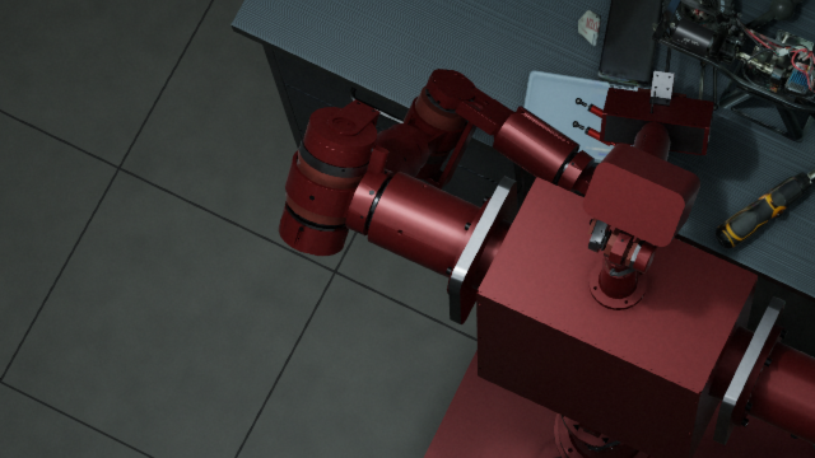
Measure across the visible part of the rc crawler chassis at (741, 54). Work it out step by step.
Actual size: about 7.4 cm
Edge pixels: (730, 78), (753, 30)
Size in the image = sqrt((753 - 730)^2 + (78 - 30)^2) = 53 px
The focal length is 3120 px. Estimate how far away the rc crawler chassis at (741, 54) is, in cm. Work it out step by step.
Distance from the camera = focal length * actual size / size in the image = 3120 * 7.4 / 53 = 435.6 cm
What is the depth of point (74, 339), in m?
5.012
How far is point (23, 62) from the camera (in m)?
5.153
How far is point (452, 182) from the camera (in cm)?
465.3
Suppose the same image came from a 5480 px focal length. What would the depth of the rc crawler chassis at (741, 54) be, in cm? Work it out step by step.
Distance from the camera = focal length * actual size / size in the image = 5480 * 7.4 / 53 = 765.1 cm
